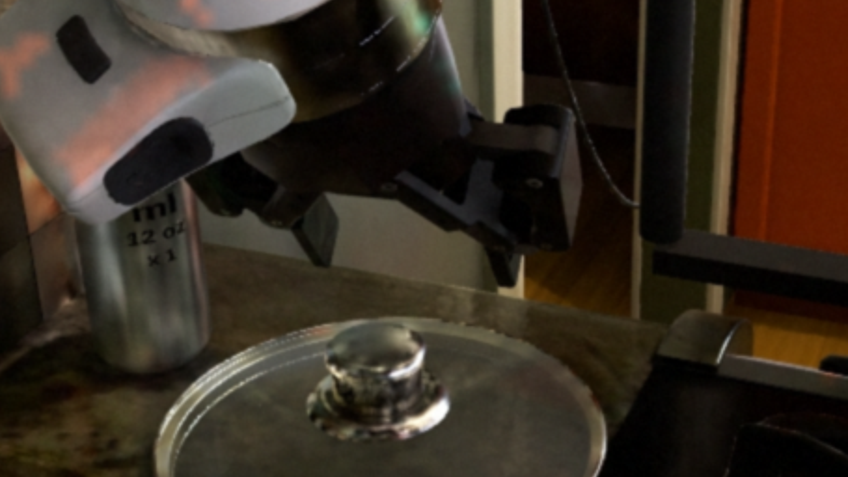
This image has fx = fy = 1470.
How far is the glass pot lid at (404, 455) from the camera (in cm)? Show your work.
Actual size ≈ 18.9 cm
Edge pixels: (152, 455), (605, 455)
Size in the image = 605 - 152 = 453 px
Depth = focal length * actual size / size in the image = 1470 * 18.9 / 453 = 61.3 cm
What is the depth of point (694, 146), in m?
2.27
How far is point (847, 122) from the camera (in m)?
2.26
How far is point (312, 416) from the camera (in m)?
0.61
